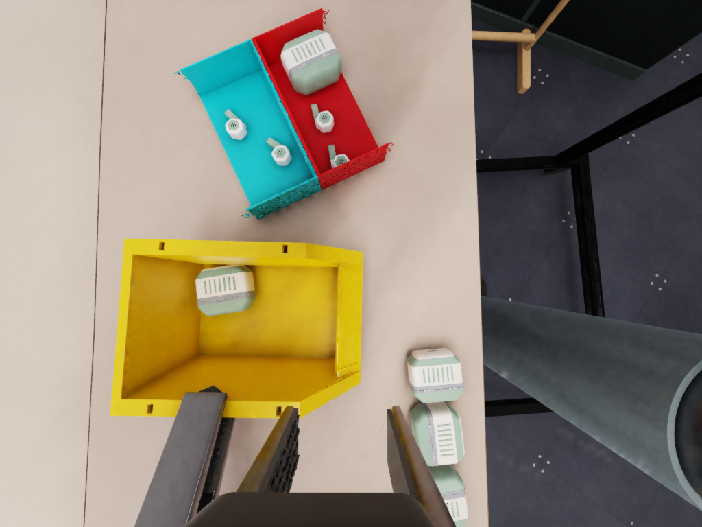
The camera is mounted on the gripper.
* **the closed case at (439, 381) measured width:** 5 centimetres
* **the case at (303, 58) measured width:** 5 centimetres
